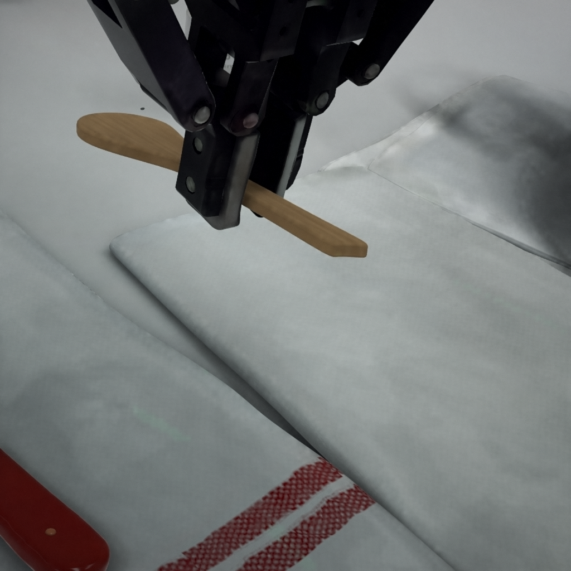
Operator: In the actual world, point (80, 511) is how far from the wooden spoon located at (121, 131), in millimeters?
Robot: Best guess: 124 mm.
Operator: Please give distance of point (109, 499) from point (322, 257). Report lengths in millimeters.
Robot: About 156 mm apart.
Operator: distance from camera to point (322, 257), in millimeters?
Robot: 436 mm from the camera.
Operator: Can you measure point (560, 157) to point (93, 457), in millimeters?
Robot: About 318 mm, straight-line.
Operator: the depth at the wooden spoon located at (121, 131), in millimeters?
Robot: I'd say 349 mm.
Operator: Estimate the real-world distance between point (10, 121) and point (522, 129). Report lengths in millimeters.
Robot: roughly 267 mm
